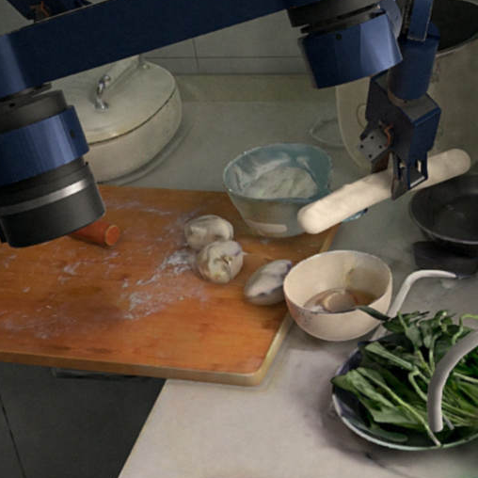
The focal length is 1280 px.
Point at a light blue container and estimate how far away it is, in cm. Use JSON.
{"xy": [277, 155], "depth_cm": 183.8}
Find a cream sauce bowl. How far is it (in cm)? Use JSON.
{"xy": [365, 276], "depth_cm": 163.9}
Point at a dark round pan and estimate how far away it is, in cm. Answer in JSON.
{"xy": [454, 208], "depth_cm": 181.7}
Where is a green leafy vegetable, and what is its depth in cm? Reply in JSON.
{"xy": [347, 384], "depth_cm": 143.9}
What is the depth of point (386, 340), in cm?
153.3
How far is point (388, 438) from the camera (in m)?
1.385
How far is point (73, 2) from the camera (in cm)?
185.1
